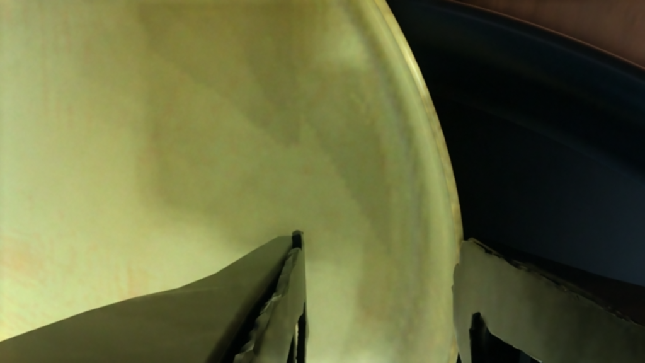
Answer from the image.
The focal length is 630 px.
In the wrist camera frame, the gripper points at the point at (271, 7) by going up.
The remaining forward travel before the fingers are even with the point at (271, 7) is 3.1 centimeters.
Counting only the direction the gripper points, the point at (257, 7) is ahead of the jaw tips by 3.2 centimeters.
